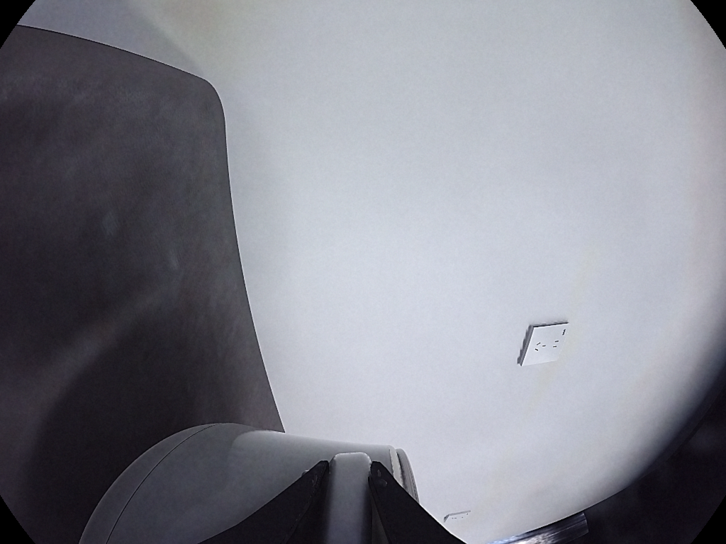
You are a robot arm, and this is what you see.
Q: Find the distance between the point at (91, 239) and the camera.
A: roughly 0.129 m
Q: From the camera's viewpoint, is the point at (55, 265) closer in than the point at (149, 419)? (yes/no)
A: yes
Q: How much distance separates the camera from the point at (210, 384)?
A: roughly 0.277 m
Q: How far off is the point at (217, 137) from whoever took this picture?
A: roughly 0.296 m
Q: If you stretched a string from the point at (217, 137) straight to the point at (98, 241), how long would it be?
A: roughly 0.214 m
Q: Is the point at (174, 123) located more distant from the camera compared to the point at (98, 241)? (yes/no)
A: yes
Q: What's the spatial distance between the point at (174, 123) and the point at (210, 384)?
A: roughly 0.270 m
